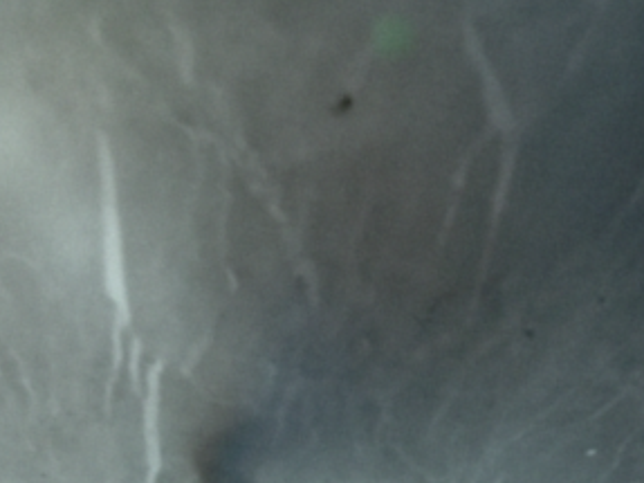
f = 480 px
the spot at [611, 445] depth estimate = 4.2 inches.
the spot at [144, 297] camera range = 2.7 inches.
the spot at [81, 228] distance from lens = 2.3 inches.
